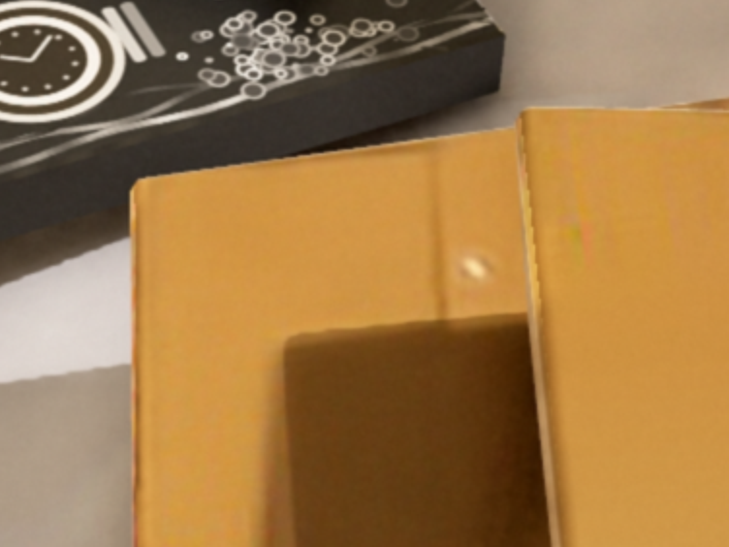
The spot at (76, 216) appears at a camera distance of 67 cm.
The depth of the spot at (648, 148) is 54 cm.
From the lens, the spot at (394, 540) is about 56 cm away.
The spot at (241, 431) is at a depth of 58 cm.
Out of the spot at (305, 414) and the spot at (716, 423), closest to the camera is the spot at (716, 423).
